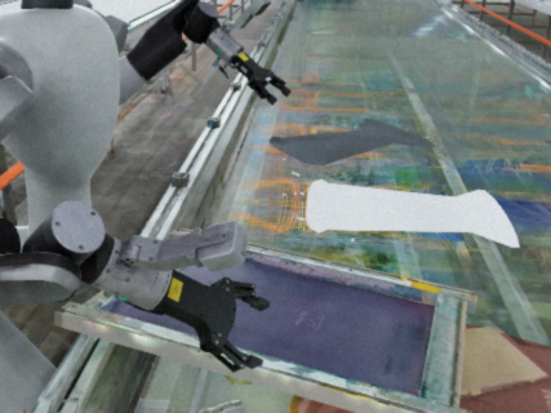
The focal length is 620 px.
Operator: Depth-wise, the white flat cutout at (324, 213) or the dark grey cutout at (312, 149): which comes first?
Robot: white flat cutout
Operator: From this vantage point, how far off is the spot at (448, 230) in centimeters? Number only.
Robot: 139
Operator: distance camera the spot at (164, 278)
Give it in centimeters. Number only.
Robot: 67
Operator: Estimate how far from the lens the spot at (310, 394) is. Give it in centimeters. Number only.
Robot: 79
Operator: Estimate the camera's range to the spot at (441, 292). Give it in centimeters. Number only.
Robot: 108
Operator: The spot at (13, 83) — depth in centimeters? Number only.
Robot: 80
